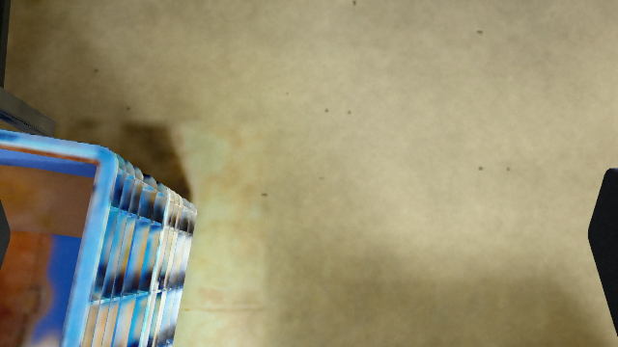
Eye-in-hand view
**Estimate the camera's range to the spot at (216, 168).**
About 1.318 m.

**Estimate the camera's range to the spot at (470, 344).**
About 1.277 m.

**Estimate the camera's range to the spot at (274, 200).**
About 1.311 m.

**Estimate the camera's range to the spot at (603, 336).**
About 1.285 m.

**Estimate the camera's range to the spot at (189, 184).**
About 1.312 m.

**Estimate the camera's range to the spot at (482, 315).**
About 1.286 m.

